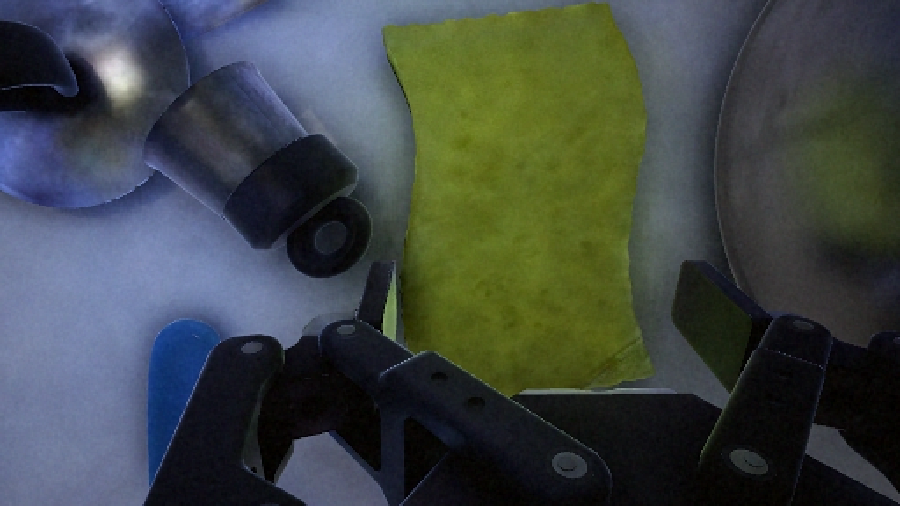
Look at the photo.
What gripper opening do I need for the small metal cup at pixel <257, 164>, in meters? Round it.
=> 0.03
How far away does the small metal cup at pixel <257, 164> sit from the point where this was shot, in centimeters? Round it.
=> 14
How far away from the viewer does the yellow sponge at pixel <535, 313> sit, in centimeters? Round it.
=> 16
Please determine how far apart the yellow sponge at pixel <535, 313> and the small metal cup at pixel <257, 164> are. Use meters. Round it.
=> 0.09
